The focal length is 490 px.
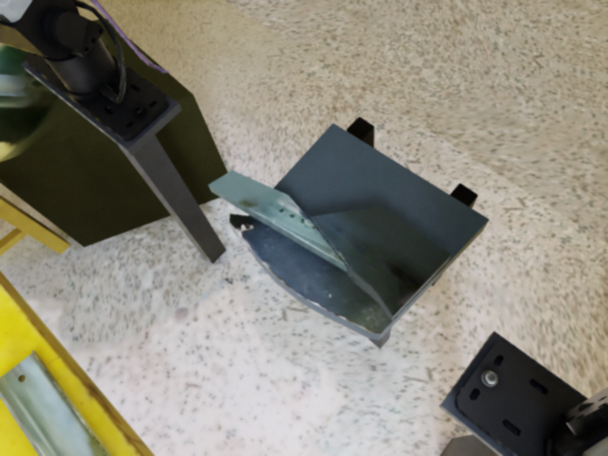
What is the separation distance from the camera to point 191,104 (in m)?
0.848

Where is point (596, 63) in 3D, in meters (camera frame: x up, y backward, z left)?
(0.401, -1.197, -0.715)

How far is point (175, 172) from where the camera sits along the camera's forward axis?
77.2 centimetres

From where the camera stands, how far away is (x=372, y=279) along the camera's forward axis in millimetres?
570

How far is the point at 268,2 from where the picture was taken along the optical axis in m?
1.387

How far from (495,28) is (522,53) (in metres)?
0.105

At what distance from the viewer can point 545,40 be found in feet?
4.069

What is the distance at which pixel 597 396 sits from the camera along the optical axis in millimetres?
318

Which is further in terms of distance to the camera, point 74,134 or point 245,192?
point 74,134

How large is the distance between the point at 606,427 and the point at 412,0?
1.307 m

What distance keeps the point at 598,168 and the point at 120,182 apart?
1015 mm

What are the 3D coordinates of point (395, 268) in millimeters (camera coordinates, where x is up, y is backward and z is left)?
(-48, -573, -107)

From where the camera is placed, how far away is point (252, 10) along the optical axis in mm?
1379

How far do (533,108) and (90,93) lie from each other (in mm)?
998

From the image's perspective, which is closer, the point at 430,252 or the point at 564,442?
the point at 564,442

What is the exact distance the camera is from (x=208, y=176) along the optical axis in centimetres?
104.5

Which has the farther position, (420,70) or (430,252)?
(420,70)
